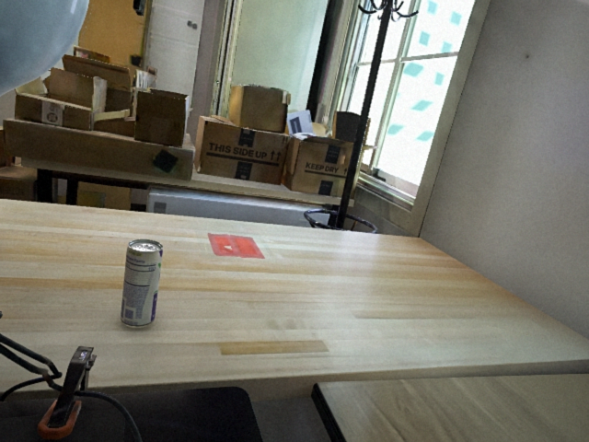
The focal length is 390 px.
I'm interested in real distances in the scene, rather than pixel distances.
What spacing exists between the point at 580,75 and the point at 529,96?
146 mm

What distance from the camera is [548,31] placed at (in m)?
1.13

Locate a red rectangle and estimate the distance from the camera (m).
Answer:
(258, 253), 1.035 m

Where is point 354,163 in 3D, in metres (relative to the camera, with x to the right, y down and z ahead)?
(0.249, -0.238, 1.617)

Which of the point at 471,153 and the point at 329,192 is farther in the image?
the point at 329,192

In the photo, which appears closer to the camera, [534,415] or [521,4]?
[534,415]

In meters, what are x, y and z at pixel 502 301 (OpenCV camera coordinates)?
(0.571, 0.221, 1.071)

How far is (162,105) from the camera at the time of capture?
1.60 meters

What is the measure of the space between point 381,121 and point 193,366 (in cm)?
175.3

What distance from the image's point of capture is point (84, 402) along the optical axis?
441 millimetres

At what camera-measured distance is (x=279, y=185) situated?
2.03 metres

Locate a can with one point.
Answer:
(138, 277)

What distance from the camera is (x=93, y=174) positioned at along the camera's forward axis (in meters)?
1.63

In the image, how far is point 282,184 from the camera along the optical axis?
6.817 feet

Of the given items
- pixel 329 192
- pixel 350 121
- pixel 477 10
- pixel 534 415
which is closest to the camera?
pixel 534 415

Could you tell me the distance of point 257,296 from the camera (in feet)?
2.67

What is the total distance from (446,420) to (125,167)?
1.49 meters

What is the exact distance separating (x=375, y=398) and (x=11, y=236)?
81.3 cm

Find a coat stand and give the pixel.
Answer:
[380, 40]

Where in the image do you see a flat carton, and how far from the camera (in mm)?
(52, 141), 1523 mm

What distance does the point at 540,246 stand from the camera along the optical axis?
3.572 ft
